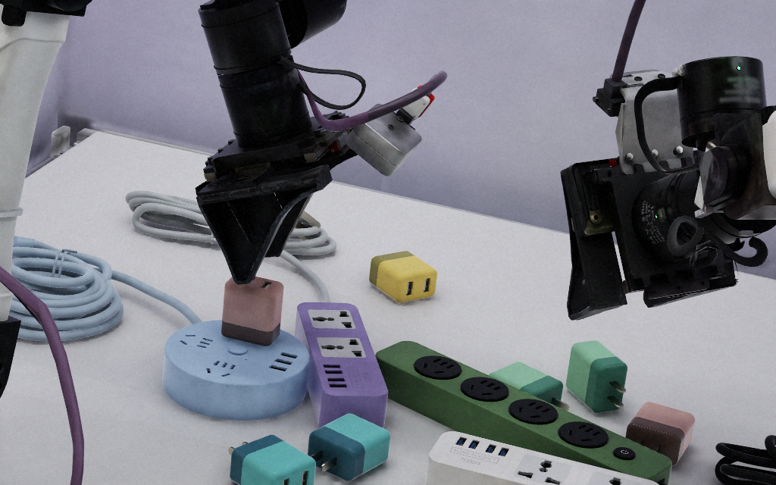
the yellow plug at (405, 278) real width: 0.06 meters
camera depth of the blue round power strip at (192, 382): 1.45 meters
